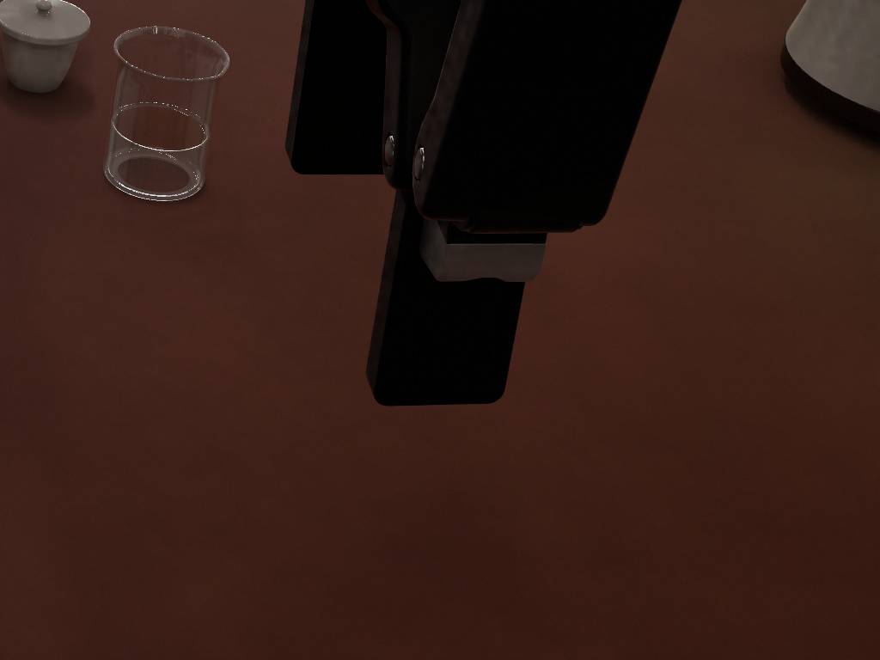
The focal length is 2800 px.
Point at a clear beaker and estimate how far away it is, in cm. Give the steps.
Pixel: (180, 102)
Endpoints: (158, 200), (173, 27)
Size in pixels = √((173 − 158)² + (200 − 27)²) = 174 px
Actual size ≈ 9.0 cm
Distance = focal length × actual size / size in pixels = 2800 × 9.0 / 174 = 144.8 cm
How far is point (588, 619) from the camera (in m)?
1.182
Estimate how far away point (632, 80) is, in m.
0.383
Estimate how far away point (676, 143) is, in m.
1.585
